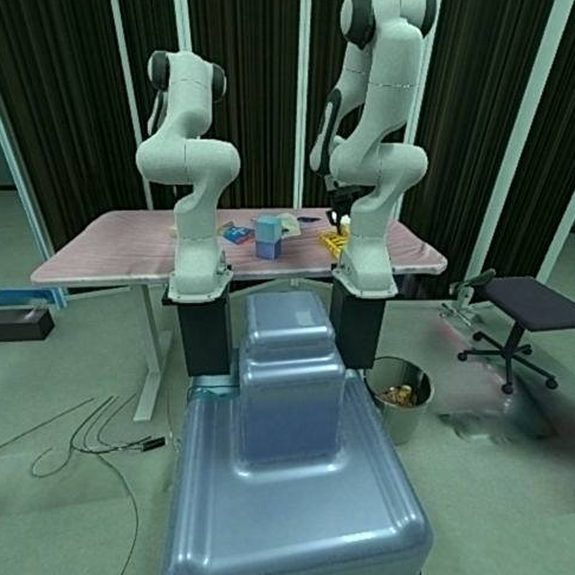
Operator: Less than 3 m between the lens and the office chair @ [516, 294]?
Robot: Yes
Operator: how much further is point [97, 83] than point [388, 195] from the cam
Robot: 0.78 m
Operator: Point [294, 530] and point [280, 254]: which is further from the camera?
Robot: Point [280, 254]
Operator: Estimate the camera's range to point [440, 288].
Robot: 2.13 m
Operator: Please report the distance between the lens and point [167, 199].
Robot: 1.90 m
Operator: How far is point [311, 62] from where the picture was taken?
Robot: 1.70 m
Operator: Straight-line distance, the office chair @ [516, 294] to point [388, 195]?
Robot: 1.16 m
